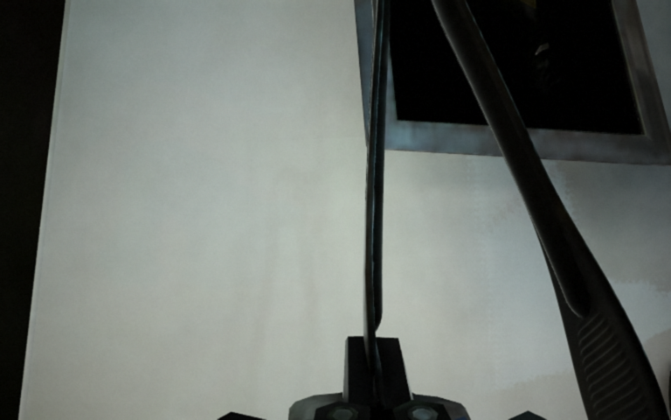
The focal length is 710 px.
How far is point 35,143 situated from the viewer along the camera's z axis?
1242mm

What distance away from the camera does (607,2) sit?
453mm

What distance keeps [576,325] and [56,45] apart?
51.80 inches

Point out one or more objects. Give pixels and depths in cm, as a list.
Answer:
- black utensils (602,323): 17.8 cm

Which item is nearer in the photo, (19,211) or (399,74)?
(399,74)

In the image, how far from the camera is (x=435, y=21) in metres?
0.766

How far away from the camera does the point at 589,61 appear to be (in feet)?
1.545

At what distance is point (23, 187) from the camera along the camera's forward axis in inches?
47.55

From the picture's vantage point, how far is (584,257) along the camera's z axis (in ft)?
0.601

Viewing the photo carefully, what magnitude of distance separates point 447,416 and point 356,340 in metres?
0.044

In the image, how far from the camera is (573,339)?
19.3 centimetres

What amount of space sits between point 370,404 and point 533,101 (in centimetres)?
48.4

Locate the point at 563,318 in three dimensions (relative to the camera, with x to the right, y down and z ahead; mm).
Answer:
(63, 30, 197)

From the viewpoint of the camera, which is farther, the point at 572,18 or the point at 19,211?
the point at 19,211

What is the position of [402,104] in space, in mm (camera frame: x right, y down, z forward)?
(70, -111, 751)

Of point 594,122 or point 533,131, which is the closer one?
point 533,131

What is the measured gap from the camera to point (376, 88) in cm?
21.1

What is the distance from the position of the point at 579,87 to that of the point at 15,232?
38.89 inches
